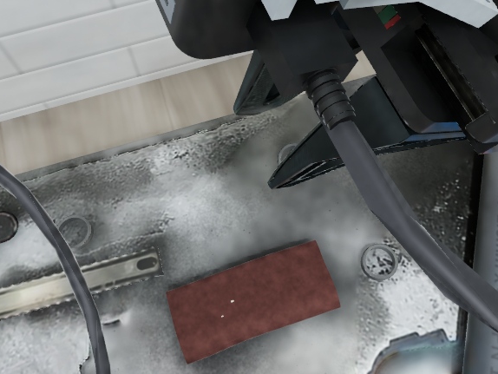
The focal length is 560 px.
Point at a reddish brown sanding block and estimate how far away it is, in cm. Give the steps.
Location: (271, 283)
Edge pixels: (175, 328), (328, 271)
Size in pixels = √((328 − 175)² + (328 − 271)²) = 163 px
Real size ≈ 9.4 cm
Depth = focal length × real size / size in pixels = 560 × 9.4 / 163 = 32.3 cm
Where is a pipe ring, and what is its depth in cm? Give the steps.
Location: (383, 246)
Edge pixels: (366, 249), (392, 275)
Size in pixels = √((392 − 366)² + (275 − 249)²) = 37 px
Real size ≈ 2.2 cm
Depth = focal length × real size / size in pixels = 560 × 2.2 / 37 = 33.3 cm
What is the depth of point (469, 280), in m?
0.10
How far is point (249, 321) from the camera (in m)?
0.32
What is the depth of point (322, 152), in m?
0.19
